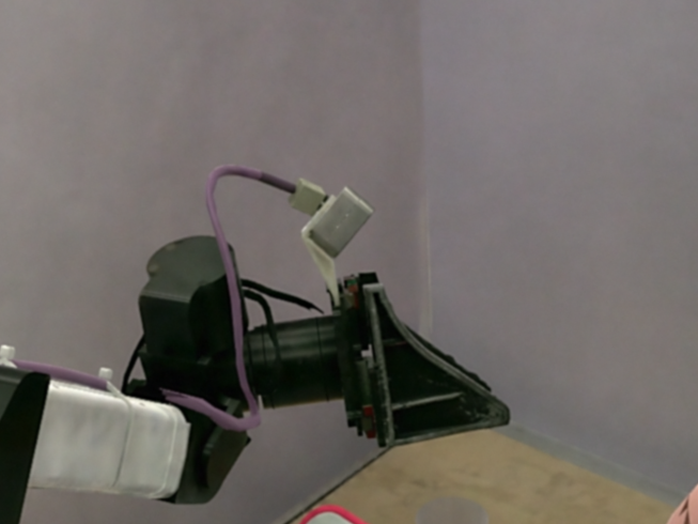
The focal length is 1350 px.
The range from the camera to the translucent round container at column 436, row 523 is 46.1 in.
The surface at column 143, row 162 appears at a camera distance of 40.7 in.
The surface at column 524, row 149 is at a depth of 48.0 in.
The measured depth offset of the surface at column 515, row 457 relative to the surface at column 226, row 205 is 6.7 in.
